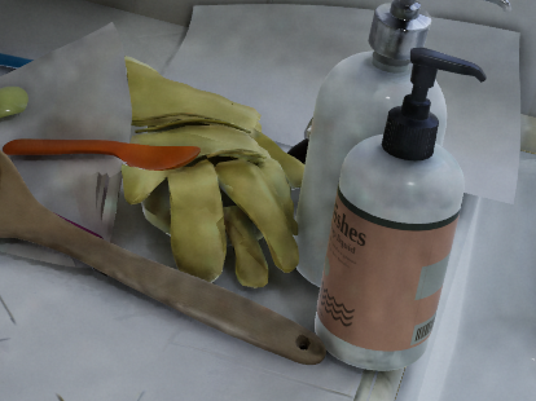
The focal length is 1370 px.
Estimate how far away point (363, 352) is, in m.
0.760
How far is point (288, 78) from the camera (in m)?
1.052
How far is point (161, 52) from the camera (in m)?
1.066
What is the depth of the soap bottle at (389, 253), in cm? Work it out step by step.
Physical size ≈ 6.6 cm
Opposite edges: (327, 243), (447, 264)
Size in pixels = sqrt((447 - 327)^2 + (264 - 243)^2) = 122 px
Depth = focal length * physical size / size in pixels = 1370 * 6.6 / 122 = 74.1 cm
